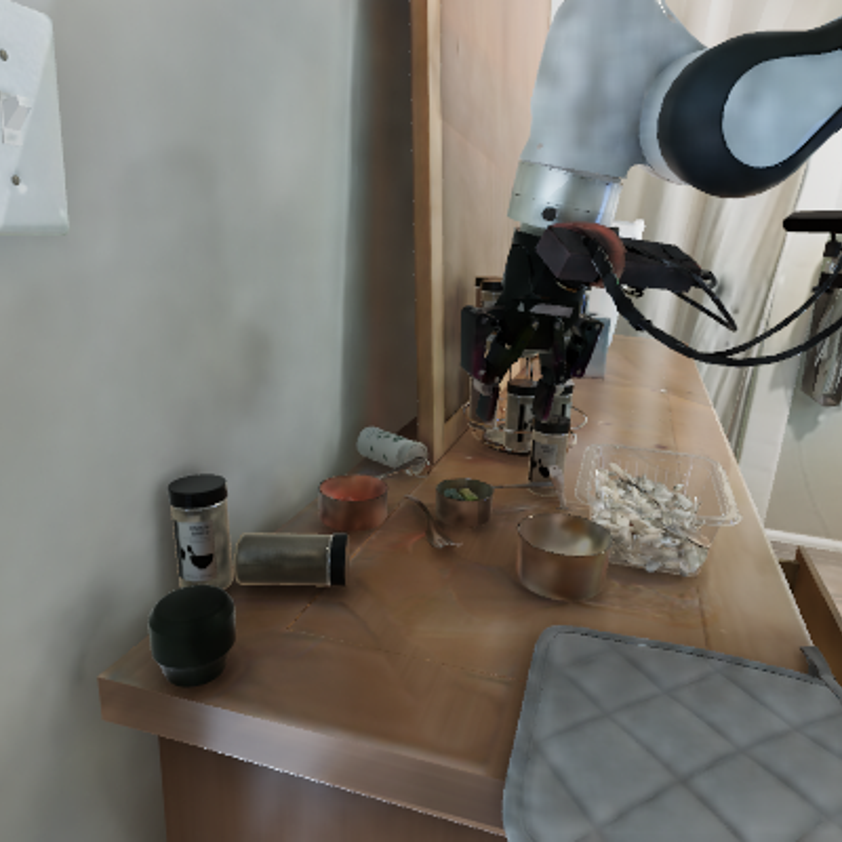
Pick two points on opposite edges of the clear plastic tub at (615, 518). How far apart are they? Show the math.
Real span ≈ 14.1 cm
Edges: (575, 495), (738, 523)
Span in the image = √((738 − 575)² + (523 − 495)²) = 165 px
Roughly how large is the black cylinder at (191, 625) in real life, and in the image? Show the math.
Real span ≈ 6.4 cm
Edges: (191, 585), (191, 685)
Span in the image = 685 − 585 = 100 px
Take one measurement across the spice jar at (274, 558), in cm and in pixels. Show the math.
Real span ≈ 7.7 cm
Edges: (234, 558), (330, 558)
Span in the image = 330 − 234 = 96 px
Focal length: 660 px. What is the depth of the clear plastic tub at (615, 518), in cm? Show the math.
Distance from the camera = focal length × real span ÷ span in the image = 660 × 14.1 ÷ 165 = 56.4 cm
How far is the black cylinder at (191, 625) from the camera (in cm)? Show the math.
Distance from the camera = focal length × real span ÷ span in the image = 660 × 6.4 ÷ 100 = 42.2 cm
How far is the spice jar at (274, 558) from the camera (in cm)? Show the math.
Distance from the camera = focal length × real span ÷ span in the image = 660 × 7.7 ÷ 96 = 52.9 cm
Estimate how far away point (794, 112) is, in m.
0.415
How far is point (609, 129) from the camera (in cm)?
49.8
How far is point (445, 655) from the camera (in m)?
0.479
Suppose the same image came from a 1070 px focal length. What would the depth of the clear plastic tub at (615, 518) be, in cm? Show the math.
Distance from the camera = focal length × real span ÷ span in the image = 1070 × 14.1 ÷ 165 = 91.4 cm
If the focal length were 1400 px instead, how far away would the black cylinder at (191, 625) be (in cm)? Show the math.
Distance from the camera = focal length × real span ÷ span in the image = 1400 × 6.4 ÷ 100 = 89.6 cm
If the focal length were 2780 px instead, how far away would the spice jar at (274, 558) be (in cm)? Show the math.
Distance from the camera = focal length × real span ÷ span in the image = 2780 × 7.7 ÷ 96 = 223.0 cm
